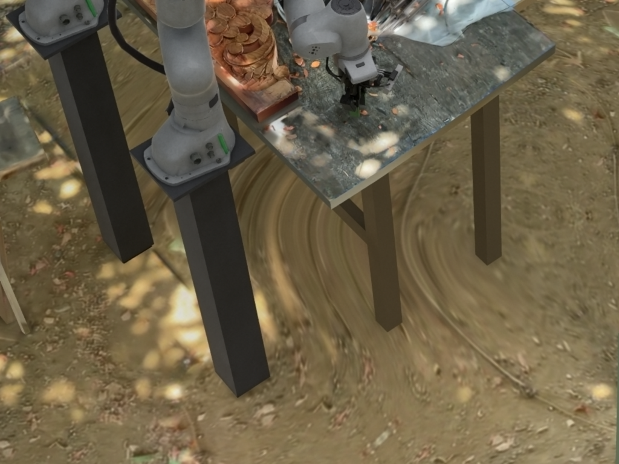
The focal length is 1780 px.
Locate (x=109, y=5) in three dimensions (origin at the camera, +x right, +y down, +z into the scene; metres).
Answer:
(-0.444, -0.503, 3.936)

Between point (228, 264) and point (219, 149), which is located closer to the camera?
point (219, 149)

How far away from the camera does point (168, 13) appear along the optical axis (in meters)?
3.880

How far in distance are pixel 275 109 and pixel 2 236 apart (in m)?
1.099

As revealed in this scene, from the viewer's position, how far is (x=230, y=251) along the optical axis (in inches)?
178.44

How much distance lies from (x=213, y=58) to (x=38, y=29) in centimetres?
47.6

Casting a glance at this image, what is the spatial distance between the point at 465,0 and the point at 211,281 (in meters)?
0.967

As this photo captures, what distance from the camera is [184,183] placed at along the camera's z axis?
4213mm

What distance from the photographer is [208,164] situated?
4231 millimetres

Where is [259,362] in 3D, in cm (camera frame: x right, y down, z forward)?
(-13.9, 36.3, 494.4)

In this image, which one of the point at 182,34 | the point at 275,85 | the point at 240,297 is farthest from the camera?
the point at 240,297

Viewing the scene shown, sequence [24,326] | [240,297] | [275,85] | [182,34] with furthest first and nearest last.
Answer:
[24,326]
[240,297]
[275,85]
[182,34]

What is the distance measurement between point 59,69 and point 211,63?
865 millimetres

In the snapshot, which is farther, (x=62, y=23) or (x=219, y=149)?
(x=62, y=23)

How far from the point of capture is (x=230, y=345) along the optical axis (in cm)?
480.5

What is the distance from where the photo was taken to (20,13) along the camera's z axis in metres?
4.624

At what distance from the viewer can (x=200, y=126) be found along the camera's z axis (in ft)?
13.654

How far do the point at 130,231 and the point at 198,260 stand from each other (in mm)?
754

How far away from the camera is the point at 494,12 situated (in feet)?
14.681

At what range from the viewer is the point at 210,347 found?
194.72 inches

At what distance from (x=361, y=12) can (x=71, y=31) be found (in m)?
0.910

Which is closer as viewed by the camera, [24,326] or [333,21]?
[333,21]

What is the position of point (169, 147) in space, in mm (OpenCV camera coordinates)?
(-330, -199, 4187)
